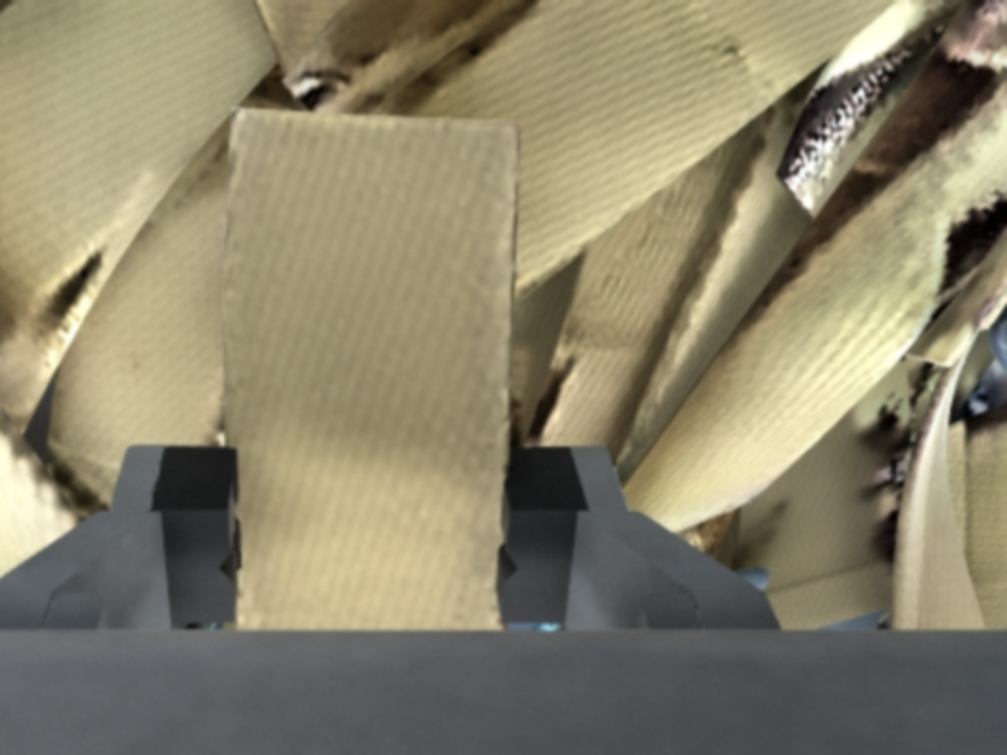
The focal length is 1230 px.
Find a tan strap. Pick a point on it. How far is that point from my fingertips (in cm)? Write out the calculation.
Where the fingertips would meet: at (366, 482), depth ≈ 16.9 cm
Tan strap: at (768, 370), depth ≈ 20.6 cm
Ahead = object depth - fingertip depth = 20.6 - 16.9 = 3.7 cm
Right of the fingertips ≈ 6.8 cm
Down from the fingertips ≈ -1.6 cm
Total distance = √(ahead² + right² + down²) = √(3.7² + 6.8² + (-1.6)²) = 7.9 cm
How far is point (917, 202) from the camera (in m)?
0.20
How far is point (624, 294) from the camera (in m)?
0.20
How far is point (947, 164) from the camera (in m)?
0.20
